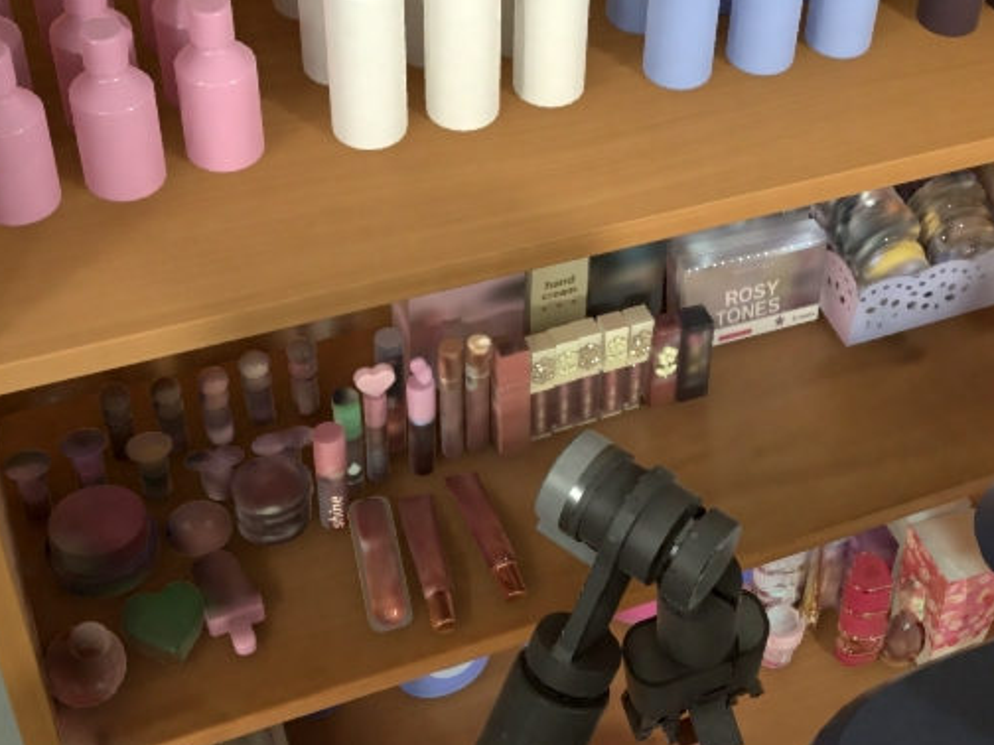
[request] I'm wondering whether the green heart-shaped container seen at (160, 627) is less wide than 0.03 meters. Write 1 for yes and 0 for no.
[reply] 0
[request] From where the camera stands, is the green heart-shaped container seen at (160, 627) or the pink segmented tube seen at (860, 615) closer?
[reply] The green heart-shaped container.
